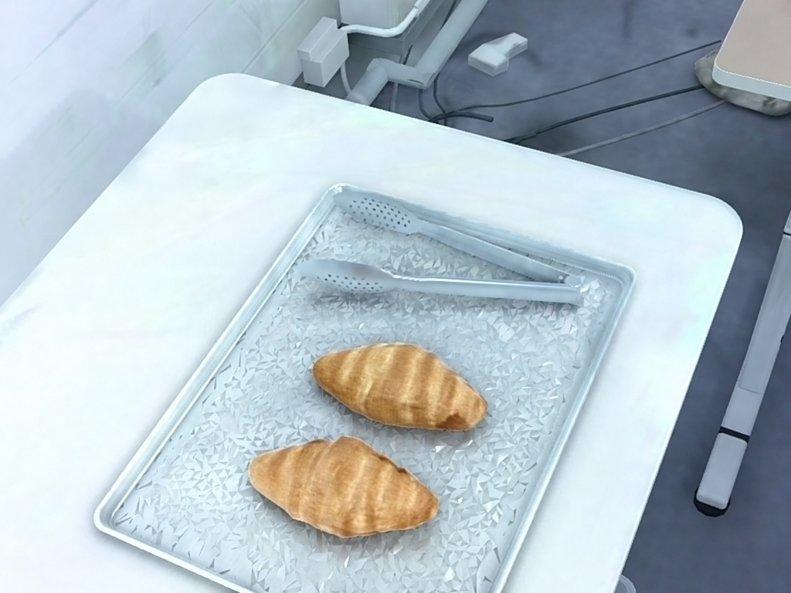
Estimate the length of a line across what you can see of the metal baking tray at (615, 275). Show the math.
Actual size ~ 30.8 cm
Edges: (220, 336), (549, 479)
Size in pixels = sqrt((549 - 220)**2 + (479 - 336)**2) = 359 px
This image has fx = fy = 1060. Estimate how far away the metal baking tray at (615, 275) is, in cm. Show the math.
Depth = focal length * actual size / size in pixels = 1060 * 30.8 / 359 = 90.9 cm
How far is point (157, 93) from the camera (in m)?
2.02
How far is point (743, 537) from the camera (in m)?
1.75
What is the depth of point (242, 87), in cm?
116.6
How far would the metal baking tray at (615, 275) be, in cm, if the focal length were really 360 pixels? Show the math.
Depth = focal length * actual size / size in pixels = 360 * 30.8 / 359 = 30.9 cm
